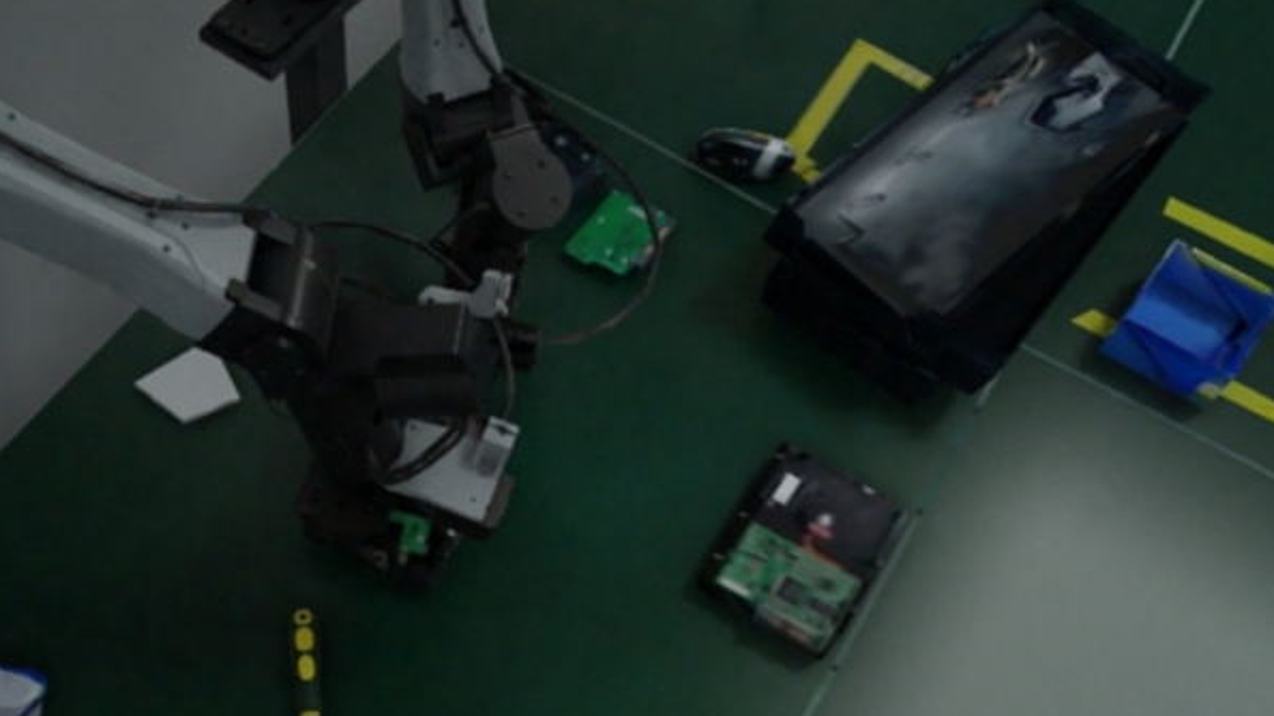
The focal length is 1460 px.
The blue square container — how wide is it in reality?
~98 mm
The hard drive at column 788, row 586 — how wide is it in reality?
~109 mm
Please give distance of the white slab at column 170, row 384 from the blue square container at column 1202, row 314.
~849 mm
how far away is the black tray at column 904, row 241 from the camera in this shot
~1149 mm
